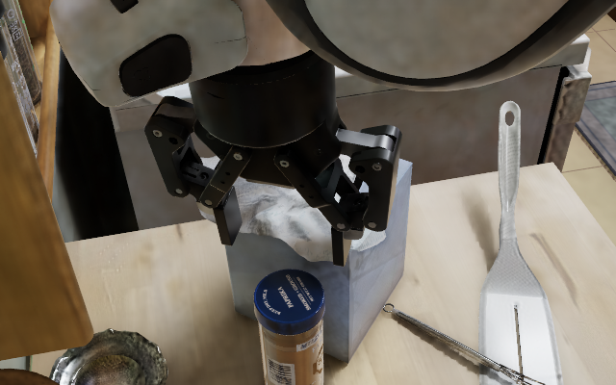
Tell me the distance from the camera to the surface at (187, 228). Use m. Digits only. 0.716
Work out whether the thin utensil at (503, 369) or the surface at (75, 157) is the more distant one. surface at (75, 157)
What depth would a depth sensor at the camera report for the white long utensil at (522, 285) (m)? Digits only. 0.645
